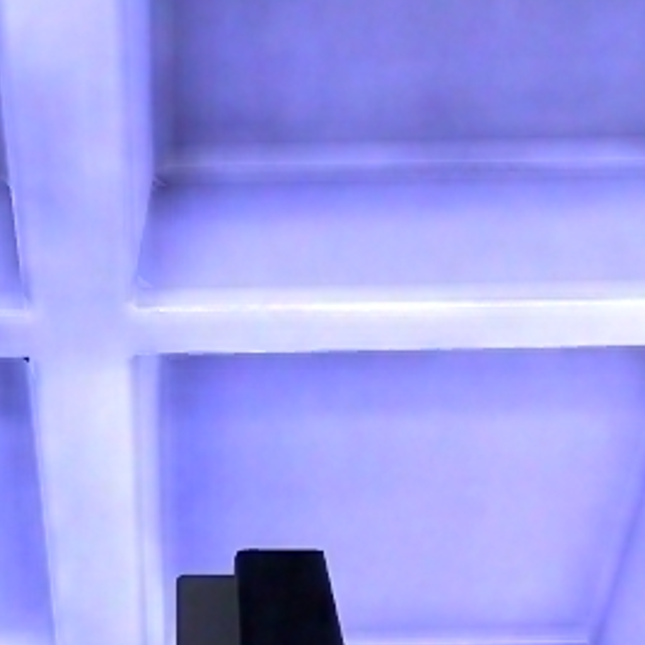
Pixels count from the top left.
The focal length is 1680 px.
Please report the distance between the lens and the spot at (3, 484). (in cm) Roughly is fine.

15 cm, roughly.

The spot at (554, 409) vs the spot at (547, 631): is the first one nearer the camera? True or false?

true

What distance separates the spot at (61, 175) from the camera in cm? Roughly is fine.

Depth: 11 cm.

